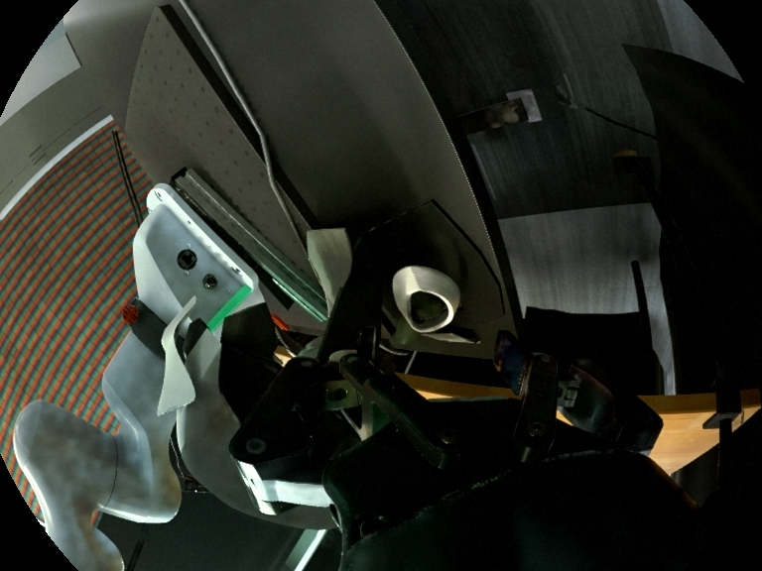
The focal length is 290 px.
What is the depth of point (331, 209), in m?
0.245
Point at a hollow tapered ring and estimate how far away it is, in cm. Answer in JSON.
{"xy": [437, 288], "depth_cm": 19.0}
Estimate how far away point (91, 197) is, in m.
0.607
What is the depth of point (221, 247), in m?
0.271
